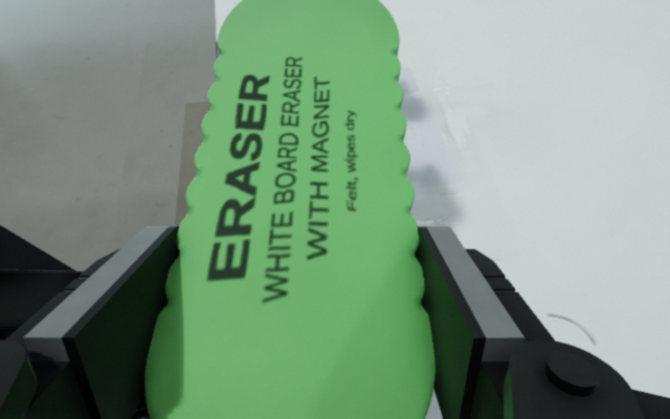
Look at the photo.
quick q: the point at (418,147) under 56 centimetres from the cam?
Answer:
yep
Distance from camera: which is greater, the point at (570,172) or the point at (362,232)? Tell me briefly.
Answer:
The point at (570,172).
Please report the distance between the lens and the point at (347,128). No need to be exact. Answer in a sentence.
Answer:
The camera is 9 centimetres from the point at (347,128).
Work out which of the point at (431,378) and the point at (168,145) is closer to the camera. Tell me briefly.
Answer:
Closer: the point at (431,378)
Give me the depth of the point at (380,188). No need to be exact. Answer in a sentence.
Answer:
It's about 9 centimetres away.
